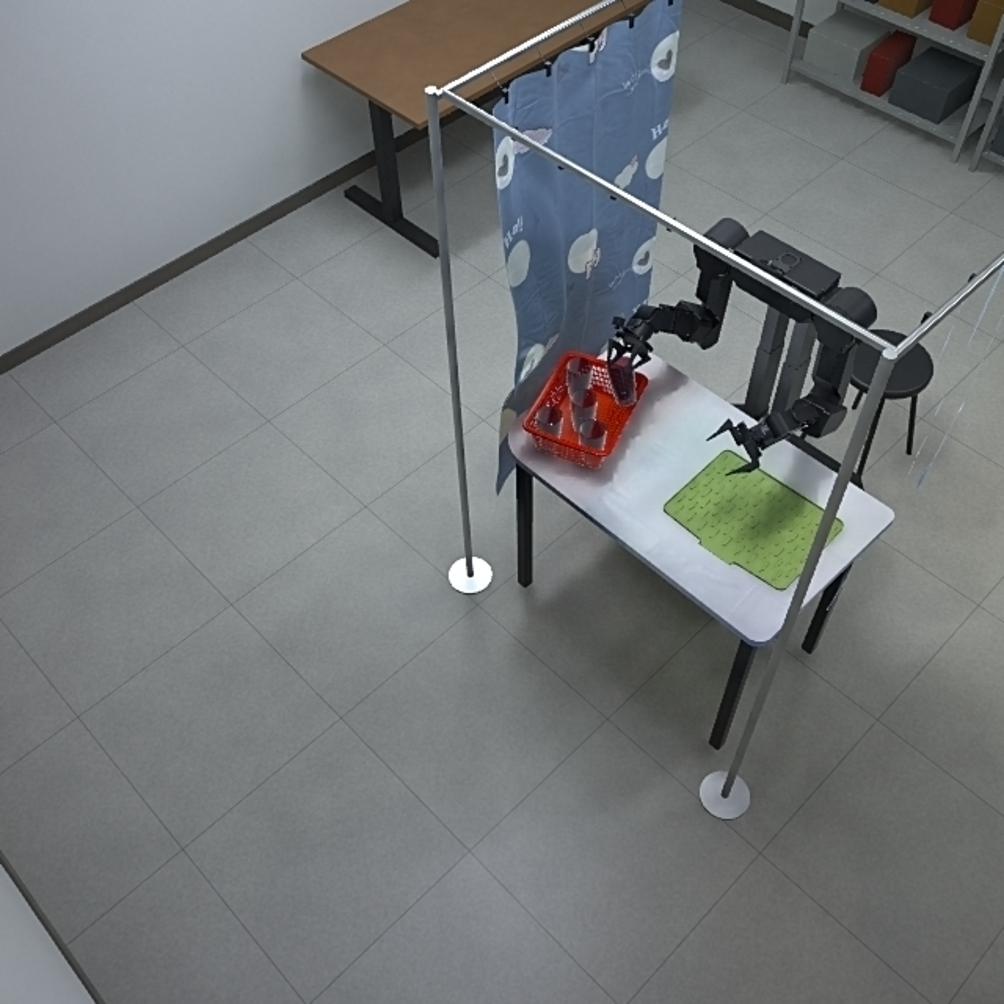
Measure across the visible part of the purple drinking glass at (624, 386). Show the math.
Actual span: about 13.8 cm
Edge pixels: (617, 357), (629, 405)
Apparent span = sqrt((629 - 617)^2 + (405 - 357)^2) = 49 px
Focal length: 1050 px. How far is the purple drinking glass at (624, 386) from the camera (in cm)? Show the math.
Distance = focal length * actual span / apparent span = 1050 * 13.8 / 49 = 295.7 cm
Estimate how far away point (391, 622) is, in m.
3.580
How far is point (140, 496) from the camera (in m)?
3.935
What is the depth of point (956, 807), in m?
3.146
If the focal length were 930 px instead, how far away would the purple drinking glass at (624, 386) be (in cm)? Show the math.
Distance = focal length * actual span / apparent span = 930 * 13.8 / 49 = 261.9 cm
